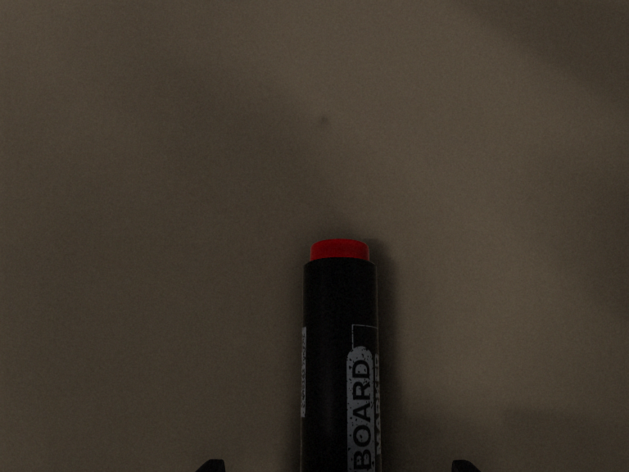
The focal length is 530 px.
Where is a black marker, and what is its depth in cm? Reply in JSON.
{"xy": [331, 316], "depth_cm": 12.2}
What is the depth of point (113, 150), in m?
0.157
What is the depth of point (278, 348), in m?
0.138
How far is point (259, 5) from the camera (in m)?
0.170
